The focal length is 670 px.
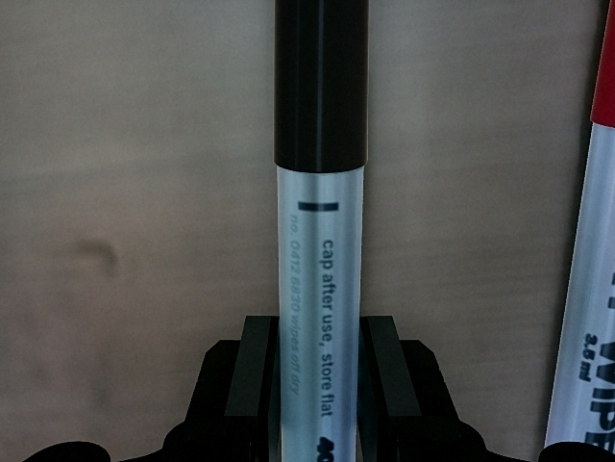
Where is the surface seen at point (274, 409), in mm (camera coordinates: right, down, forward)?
(-6, 31, 117)

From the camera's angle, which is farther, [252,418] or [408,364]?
[408,364]

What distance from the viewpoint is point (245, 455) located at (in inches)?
3.59

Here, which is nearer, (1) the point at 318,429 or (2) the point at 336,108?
(2) the point at 336,108

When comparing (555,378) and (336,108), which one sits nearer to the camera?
(336,108)

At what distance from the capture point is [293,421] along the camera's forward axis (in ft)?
0.431

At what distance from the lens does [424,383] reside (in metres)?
0.117

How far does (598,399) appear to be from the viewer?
0.143 metres

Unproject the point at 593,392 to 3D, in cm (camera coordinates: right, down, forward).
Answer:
(6.0, 3.4, 14.3)

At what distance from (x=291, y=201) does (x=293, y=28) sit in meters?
0.029

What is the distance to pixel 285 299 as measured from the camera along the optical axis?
0.124 meters

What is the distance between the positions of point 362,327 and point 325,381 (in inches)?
0.48

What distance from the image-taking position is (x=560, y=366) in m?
0.148

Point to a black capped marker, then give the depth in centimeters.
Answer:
[322, 199], 11.4 centimeters

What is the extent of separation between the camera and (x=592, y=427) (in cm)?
14.5

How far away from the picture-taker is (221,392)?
4.52 inches

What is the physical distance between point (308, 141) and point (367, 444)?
0.175 ft

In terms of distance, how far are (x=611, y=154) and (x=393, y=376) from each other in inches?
2.39
